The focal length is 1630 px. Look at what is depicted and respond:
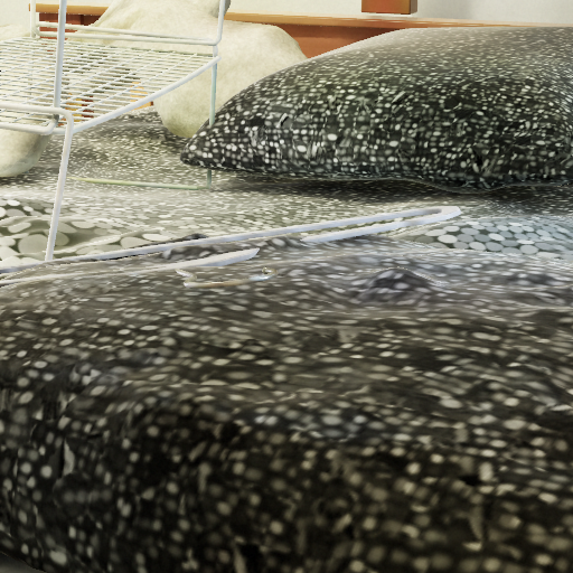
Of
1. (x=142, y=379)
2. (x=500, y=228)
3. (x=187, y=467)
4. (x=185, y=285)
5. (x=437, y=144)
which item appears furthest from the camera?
(x=437, y=144)

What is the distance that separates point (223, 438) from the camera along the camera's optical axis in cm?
70.9

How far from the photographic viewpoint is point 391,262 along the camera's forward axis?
0.876 meters

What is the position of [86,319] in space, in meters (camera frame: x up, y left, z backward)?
(-0.017, 0.102, -0.831)

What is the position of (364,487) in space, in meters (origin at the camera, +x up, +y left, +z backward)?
(-0.082, -0.032, -0.666)

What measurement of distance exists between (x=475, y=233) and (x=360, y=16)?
36.24 inches

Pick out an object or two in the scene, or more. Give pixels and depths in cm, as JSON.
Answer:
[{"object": "white clothes hanger", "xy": [451, 213], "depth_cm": 103.7}, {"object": "dark speckled pillow", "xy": [470, 107], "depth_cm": 175.7}, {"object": "white wire shelf rack", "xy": [44, 111], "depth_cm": 131.4}]

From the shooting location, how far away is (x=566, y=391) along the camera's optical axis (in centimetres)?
70.0

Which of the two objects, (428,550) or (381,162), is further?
(381,162)

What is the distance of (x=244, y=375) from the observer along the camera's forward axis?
0.750 metres

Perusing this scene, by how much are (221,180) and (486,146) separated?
1.249ft

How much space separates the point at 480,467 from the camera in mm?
658

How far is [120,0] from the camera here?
2.250 metres

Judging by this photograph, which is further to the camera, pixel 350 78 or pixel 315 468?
pixel 350 78

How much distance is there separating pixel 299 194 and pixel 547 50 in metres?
0.349

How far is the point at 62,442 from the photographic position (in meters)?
0.766

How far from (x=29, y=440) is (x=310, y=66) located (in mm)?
1172

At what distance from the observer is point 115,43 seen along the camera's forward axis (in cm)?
209.5
